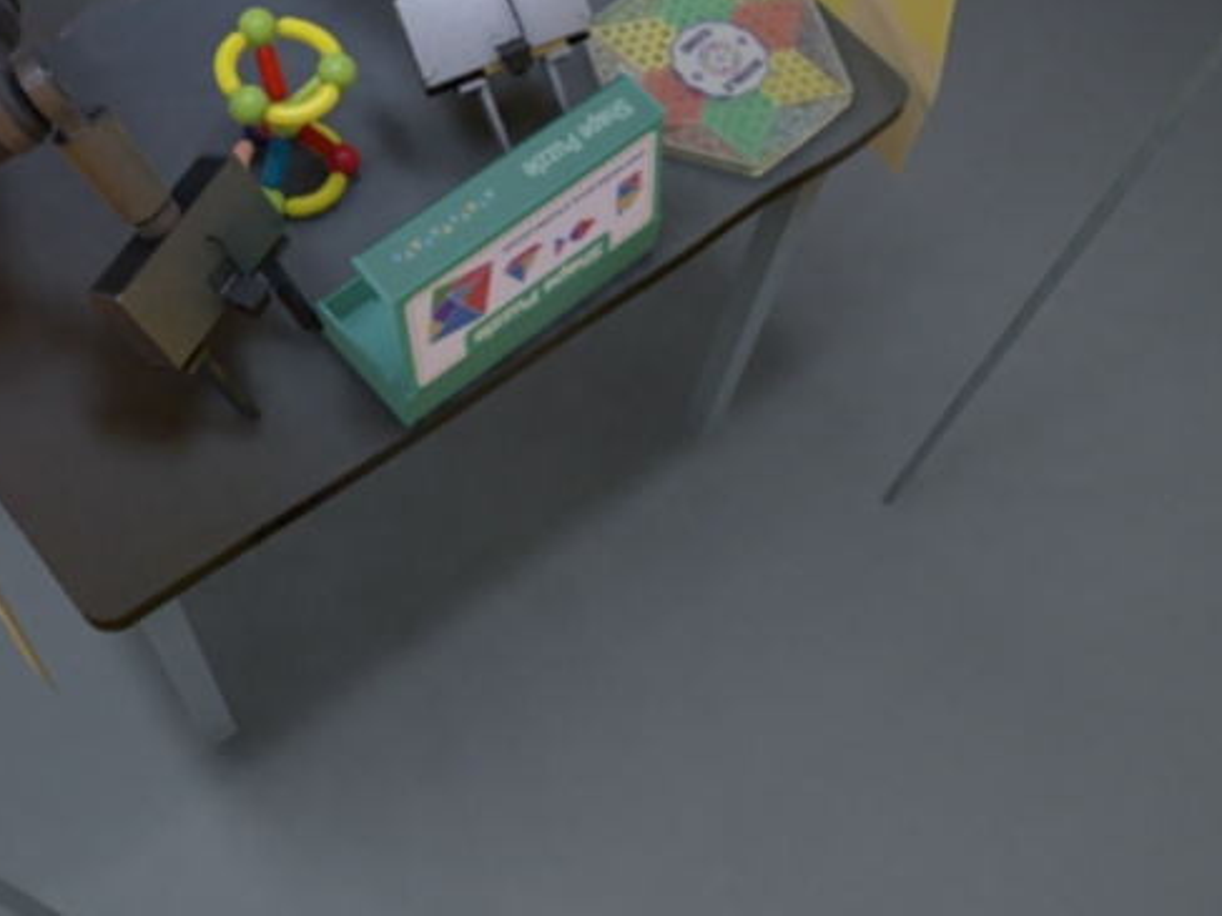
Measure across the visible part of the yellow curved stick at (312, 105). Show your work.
Actual span ≈ 6.4 cm
Endpoints: (271, 122), (338, 95)
Span in the image = √((338 − 271)² + (122 − 95)²) = 72 px
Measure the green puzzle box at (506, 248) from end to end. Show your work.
Actual span ≈ 33.9 cm
Endpoints: (350, 363), (662, 135)
Span in the image = √((662 − 350)² + (363 − 135)²) = 386 px
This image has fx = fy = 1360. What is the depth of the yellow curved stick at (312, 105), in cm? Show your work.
Distance = focal length × actual span ÷ span in the image = 1360 × 6.4 ÷ 72 = 120.9 cm
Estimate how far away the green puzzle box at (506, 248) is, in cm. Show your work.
Distance = focal length × actual span ÷ span in the image = 1360 × 33.9 ÷ 386 = 119.4 cm
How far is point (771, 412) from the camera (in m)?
2.100
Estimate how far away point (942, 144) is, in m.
2.373
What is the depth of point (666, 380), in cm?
211.5
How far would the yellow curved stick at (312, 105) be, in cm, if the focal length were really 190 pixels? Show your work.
Distance = focal length × actual span ÷ span in the image = 190 × 6.4 ÷ 72 = 16.9 cm
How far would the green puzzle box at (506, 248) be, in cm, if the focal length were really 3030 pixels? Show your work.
Distance = focal length × actual span ÷ span in the image = 3030 × 33.9 ÷ 386 = 266.1 cm
